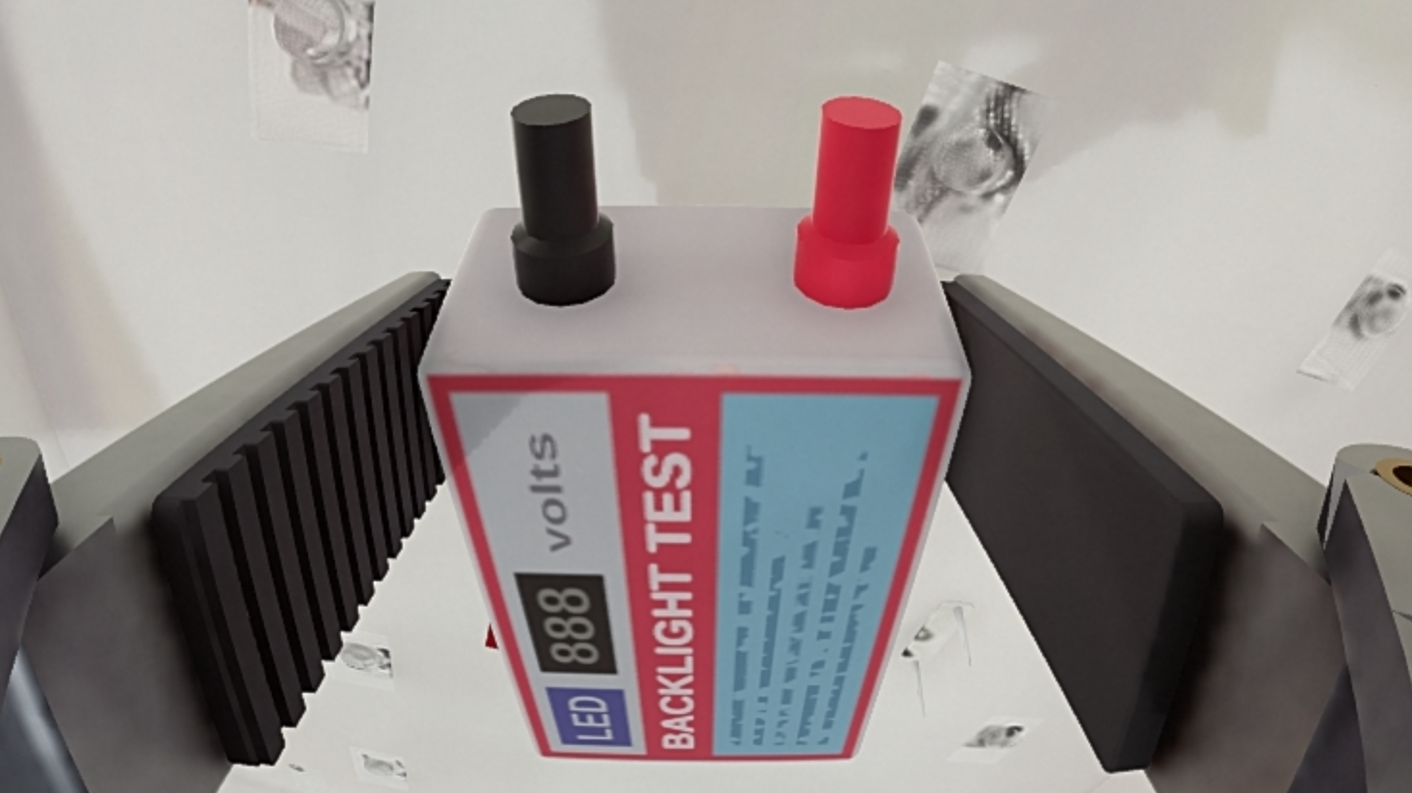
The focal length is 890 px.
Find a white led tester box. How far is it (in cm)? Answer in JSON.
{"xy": [709, 561], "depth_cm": 10.6}
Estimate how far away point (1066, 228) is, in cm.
17.5
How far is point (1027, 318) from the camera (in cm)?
8.2
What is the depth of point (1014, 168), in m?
0.17
